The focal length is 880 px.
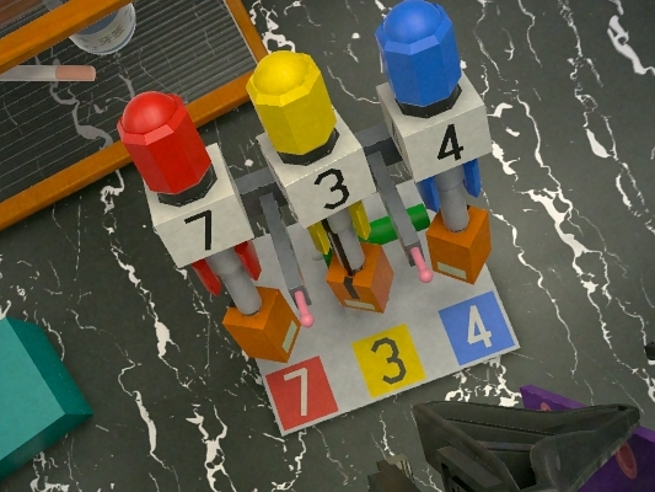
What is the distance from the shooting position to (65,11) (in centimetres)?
57.6

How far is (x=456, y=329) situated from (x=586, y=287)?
0.104 metres

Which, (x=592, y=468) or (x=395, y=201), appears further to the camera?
(x=395, y=201)

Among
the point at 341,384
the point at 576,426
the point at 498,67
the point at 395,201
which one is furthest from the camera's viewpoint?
the point at 498,67

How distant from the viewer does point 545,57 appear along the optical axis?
70.7 cm

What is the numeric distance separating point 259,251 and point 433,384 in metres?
0.167

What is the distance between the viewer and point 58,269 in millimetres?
709

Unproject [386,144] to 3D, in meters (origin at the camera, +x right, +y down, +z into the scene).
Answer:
(0.036, -0.061, 0.534)

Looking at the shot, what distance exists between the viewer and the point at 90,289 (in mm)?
703

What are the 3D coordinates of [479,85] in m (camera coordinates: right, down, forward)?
(0.122, -0.128, 0.707)

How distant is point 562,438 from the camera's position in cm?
27.1

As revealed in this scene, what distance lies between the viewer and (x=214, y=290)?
20.49 inches

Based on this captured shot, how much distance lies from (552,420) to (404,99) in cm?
19.8

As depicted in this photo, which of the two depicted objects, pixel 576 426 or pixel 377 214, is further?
pixel 377 214

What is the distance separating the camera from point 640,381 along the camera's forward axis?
654 mm

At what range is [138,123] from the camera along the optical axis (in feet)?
1.417

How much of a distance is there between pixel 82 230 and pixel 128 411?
15.1cm
